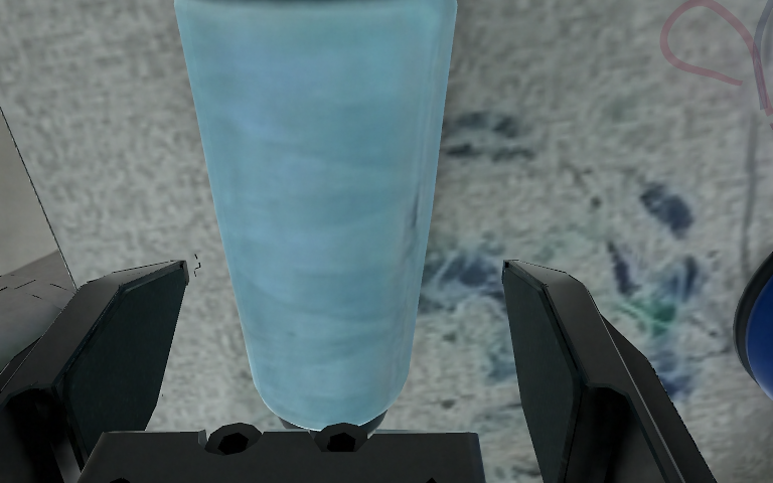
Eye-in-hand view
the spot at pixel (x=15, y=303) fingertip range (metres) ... 0.26
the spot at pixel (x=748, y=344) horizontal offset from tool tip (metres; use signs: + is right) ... 0.10
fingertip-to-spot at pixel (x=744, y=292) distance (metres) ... 0.11
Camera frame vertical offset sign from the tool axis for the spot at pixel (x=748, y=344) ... down
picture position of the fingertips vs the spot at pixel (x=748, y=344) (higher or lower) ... higher
